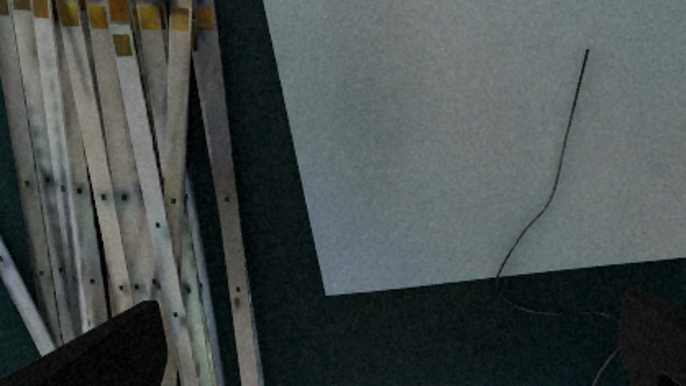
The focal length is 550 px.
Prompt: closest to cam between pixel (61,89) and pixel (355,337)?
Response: Pixel (61,89)

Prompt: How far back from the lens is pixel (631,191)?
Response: 254 mm

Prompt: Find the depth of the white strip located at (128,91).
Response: 232 mm

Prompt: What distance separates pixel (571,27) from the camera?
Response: 218 mm

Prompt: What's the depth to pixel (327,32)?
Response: 224 mm

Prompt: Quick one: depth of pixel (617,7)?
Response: 213 mm

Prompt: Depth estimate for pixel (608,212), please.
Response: 260 mm

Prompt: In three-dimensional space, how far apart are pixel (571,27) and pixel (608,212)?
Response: 92 mm

